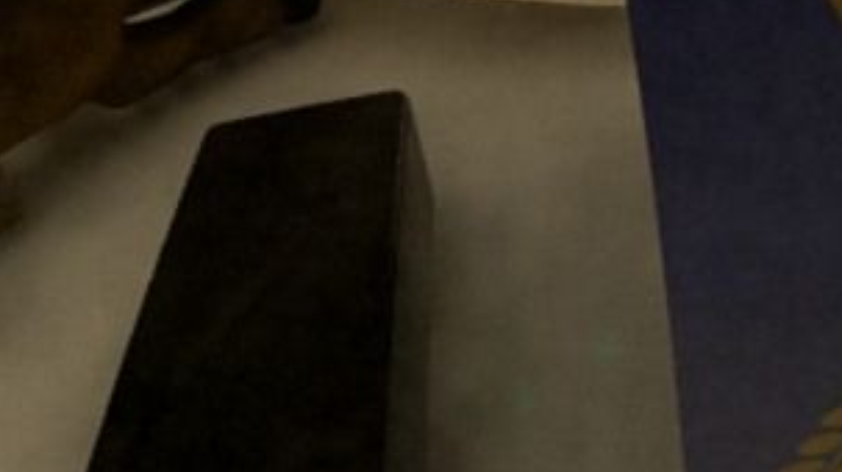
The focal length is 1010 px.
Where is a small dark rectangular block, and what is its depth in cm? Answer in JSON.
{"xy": [284, 423], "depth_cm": 15.2}
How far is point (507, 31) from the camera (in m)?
0.311
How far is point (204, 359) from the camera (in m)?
0.168
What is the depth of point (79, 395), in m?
0.216
